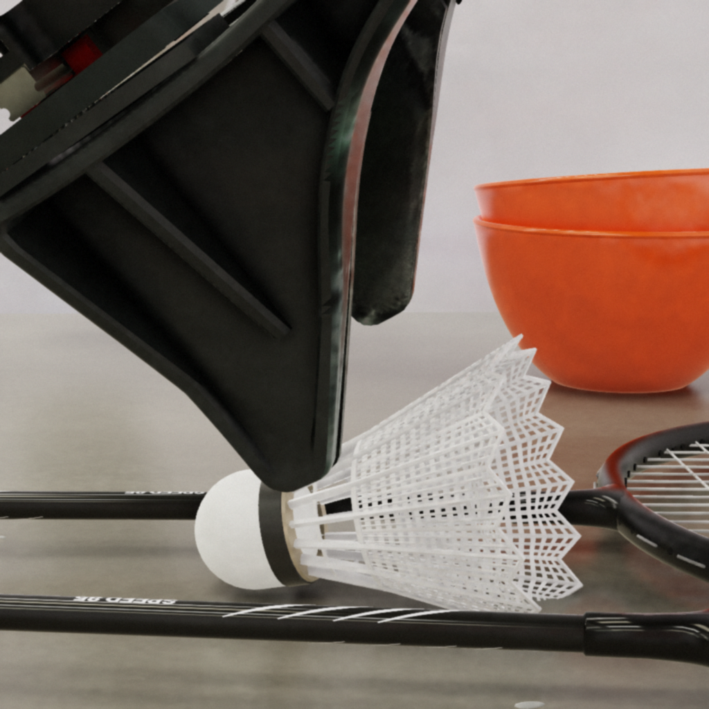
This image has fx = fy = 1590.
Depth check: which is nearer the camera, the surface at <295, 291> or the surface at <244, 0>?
the surface at <295, 291>
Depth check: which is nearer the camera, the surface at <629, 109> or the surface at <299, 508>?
the surface at <299, 508>
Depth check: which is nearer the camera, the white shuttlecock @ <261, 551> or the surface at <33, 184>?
the surface at <33, 184>
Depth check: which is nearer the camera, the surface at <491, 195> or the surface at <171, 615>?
the surface at <171, 615>
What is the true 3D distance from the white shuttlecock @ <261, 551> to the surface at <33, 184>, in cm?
11.1 cm
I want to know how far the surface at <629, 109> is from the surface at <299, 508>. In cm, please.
55.2 cm
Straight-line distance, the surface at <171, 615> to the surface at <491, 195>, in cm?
32.1 cm
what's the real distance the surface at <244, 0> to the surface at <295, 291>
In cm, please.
9.7 cm
